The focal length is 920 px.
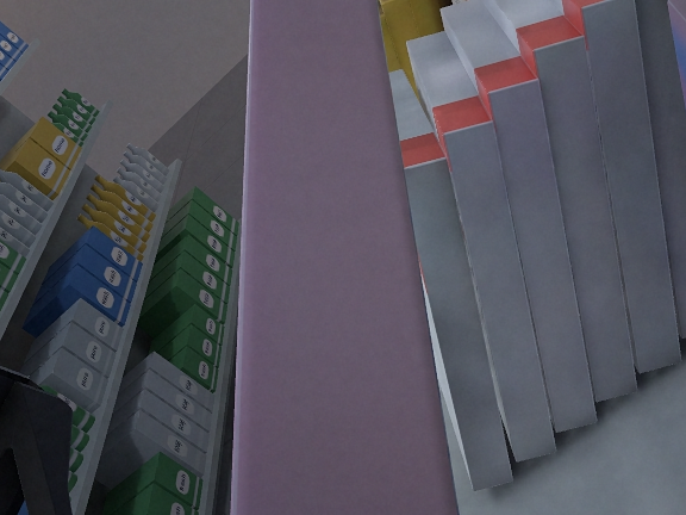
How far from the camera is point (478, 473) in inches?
16.57

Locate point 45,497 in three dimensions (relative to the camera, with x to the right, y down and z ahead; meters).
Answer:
(-0.080, 0.065, 0.253)

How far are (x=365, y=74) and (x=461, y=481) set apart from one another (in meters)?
0.362

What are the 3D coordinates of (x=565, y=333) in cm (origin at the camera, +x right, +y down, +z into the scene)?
(9.4, 3.2, 38.5)

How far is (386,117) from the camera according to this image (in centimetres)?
11.4

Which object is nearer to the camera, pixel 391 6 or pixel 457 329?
pixel 457 329

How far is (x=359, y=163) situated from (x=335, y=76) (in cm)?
1.9

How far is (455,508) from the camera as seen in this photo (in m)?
0.073

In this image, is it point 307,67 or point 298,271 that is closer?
point 298,271

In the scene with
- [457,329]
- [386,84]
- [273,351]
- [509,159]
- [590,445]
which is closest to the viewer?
[273,351]

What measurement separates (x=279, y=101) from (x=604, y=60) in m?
0.239

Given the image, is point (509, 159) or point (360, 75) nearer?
point (360, 75)

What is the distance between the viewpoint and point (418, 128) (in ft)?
1.232

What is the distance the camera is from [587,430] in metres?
0.414

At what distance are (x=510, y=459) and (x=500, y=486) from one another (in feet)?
0.048

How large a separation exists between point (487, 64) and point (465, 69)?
3.2 cm

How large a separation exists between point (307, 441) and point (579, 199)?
296 millimetres

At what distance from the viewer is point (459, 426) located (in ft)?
1.334

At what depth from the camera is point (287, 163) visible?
10.7 cm

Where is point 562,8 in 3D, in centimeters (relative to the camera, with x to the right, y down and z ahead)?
(8.3, -9.4, 34.5)

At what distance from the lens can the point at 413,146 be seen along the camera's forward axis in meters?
0.361

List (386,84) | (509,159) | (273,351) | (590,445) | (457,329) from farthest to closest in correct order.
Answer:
1. (590,445)
2. (457,329)
3. (509,159)
4. (386,84)
5. (273,351)

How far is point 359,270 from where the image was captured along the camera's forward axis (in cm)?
9.4
